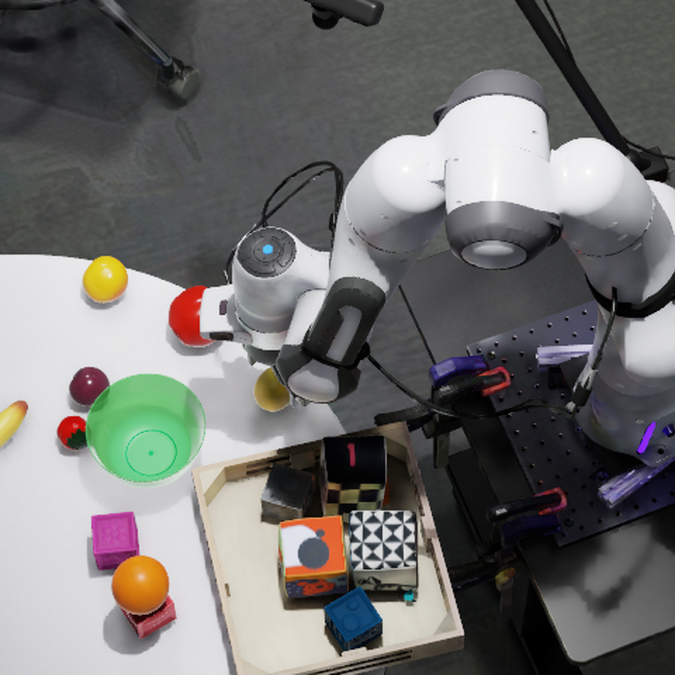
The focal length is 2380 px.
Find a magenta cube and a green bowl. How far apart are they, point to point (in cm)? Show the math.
Magenta cube: at (123, 530), depth ~ 299.8 cm
Green bowl: at (127, 416), depth ~ 310.4 cm
Offset across the image ~ 14.0 cm
Depth offset = 310.4 - 299.8 = 10.6 cm
Distance = sqrt(offset across the image**2 + depth offset**2) = sqrt(14.0**2 + 10.6**2) = 17.6 cm
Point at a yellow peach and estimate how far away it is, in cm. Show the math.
Pixel: (100, 279)
Opposite edges: (88, 296), (122, 263)
Apparent size = sqrt((122 - 88)**2 + (296 - 263)**2) = 47 px
True size ~ 6.3 cm
Distance = focal length * true size / apparent size = 2380 * 6.3 / 47 = 319.0 cm
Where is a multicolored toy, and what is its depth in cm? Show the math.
Pixel: (305, 574)
Opposite edges: (308, 517), (317, 596)
Apparent size = sqrt((317 - 308)**2 + (596 - 517)**2) = 80 px
True size ~ 10.3 cm
Distance = focal length * true size / apparent size = 2380 * 10.3 / 80 = 306.4 cm
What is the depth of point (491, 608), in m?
3.802
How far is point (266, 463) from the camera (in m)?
3.064
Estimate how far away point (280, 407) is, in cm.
310.6
